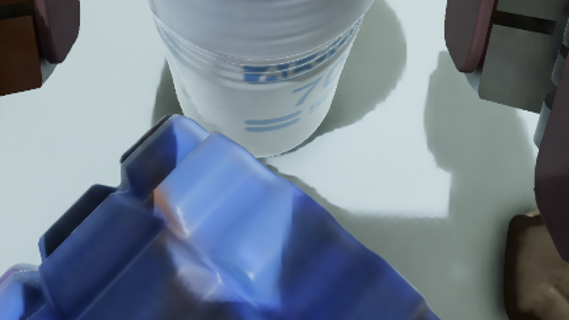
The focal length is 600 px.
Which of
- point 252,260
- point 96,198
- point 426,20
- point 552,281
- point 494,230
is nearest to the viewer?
point 252,260

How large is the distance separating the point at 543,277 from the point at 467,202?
1.62 inches

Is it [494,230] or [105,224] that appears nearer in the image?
[105,224]

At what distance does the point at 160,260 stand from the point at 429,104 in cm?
18.0

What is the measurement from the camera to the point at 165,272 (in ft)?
0.395

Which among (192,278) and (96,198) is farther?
(96,198)

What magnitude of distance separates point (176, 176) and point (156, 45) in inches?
5.96

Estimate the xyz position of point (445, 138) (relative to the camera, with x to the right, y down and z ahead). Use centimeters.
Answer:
(7.0, -0.9, 26.8)

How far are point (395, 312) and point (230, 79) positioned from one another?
0.082 m

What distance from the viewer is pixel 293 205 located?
12.3 centimetres

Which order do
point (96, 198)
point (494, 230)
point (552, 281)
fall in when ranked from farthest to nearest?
point (494, 230), point (552, 281), point (96, 198)

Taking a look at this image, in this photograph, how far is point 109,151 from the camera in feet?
0.841

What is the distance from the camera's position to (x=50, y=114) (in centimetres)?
25.9

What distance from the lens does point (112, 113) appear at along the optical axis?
261 mm

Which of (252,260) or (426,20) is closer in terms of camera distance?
(252,260)

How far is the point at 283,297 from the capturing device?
120 mm

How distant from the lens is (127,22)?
272 mm

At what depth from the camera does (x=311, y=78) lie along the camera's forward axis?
17.6 centimetres

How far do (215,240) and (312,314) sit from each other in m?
0.025

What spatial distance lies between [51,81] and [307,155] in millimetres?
119

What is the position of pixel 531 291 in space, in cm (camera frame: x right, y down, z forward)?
(9.5, 5.1, 24.1)

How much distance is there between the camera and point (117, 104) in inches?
10.32

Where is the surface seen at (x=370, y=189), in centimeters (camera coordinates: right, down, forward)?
(3.6, 1.3, 26.0)
